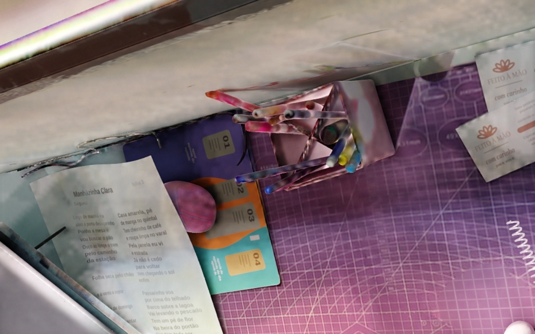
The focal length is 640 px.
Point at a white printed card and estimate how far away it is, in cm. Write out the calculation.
Pixel: (505, 136)
Edges: (495, 110), (522, 166)
Size in the image = √((522 - 495)² + (166 - 110)²) = 62 px
Actual size ≈ 5.9 cm
Depth = focal length · actual size / size in the image = 640 · 5.9 / 62 = 60.9 cm
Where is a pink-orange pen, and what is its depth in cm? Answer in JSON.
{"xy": [218, 96], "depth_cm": 55.0}
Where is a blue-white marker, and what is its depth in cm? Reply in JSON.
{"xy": [339, 150], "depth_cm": 55.1}
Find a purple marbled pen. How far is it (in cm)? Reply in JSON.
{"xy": [243, 179], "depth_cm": 56.4}
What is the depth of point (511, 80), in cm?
59.5
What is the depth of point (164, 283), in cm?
79.2
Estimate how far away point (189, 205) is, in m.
0.746
